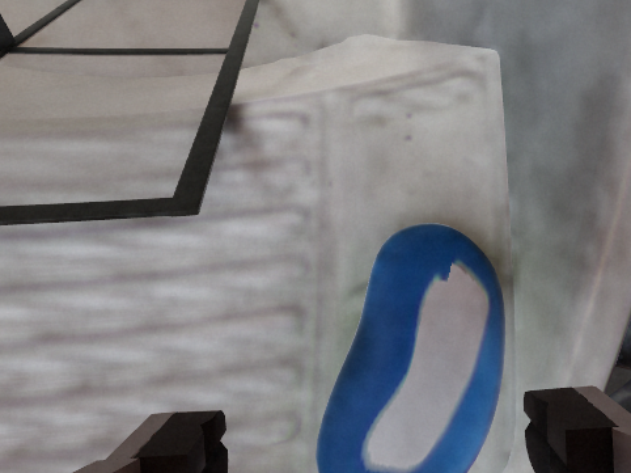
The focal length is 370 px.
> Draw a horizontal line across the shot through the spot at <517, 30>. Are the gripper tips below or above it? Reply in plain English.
In the shot, the gripper tips are below the spot at <517, 30>.
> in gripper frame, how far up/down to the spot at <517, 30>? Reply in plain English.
You'd move 131 mm up.
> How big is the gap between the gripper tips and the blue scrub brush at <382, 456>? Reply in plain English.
roughly 53 mm
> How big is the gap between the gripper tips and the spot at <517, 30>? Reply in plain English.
roughly 172 mm
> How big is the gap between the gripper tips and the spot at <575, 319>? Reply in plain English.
roughly 101 mm
